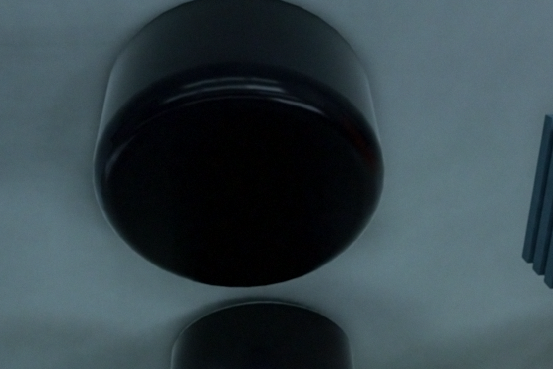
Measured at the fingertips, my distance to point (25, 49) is 6.0 centimetres.
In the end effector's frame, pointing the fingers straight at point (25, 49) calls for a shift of 4.4 centimetres to the left and 1.3 centimetres up.
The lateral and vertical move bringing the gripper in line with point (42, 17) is 3.9 centimetres to the left and 1.9 centimetres up.
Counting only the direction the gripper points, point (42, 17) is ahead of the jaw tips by 3.6 centimetres.
